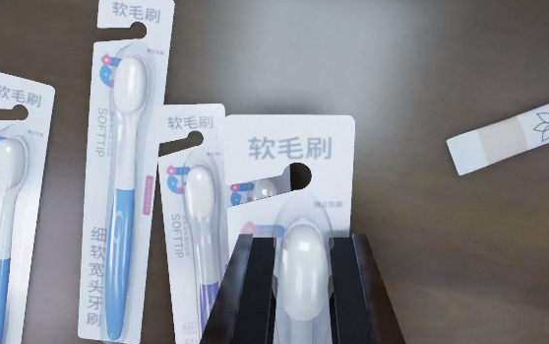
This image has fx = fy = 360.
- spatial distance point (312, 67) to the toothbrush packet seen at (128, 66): 10.0 centimeters
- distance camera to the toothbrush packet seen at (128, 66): 19.5 centimeters
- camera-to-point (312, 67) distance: 20.7 centimeters
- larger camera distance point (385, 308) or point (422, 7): point (422, 7)
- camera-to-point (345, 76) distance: 20.8 centimeters
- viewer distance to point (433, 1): 19.3 centimeters
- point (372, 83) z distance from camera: 20.8 centimeters
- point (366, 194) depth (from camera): 22.6 centimeters
